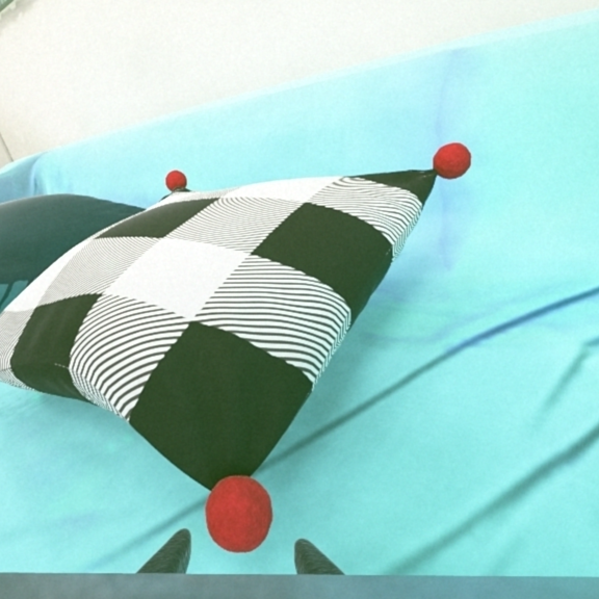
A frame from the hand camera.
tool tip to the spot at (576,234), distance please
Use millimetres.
449
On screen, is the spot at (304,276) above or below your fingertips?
above
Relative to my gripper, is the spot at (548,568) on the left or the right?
right
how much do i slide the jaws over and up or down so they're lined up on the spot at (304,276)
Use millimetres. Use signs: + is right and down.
(+37, -118)
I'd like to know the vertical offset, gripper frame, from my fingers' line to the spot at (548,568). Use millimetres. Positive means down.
+21
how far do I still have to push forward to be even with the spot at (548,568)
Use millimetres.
17
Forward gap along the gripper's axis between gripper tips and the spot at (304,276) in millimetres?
88
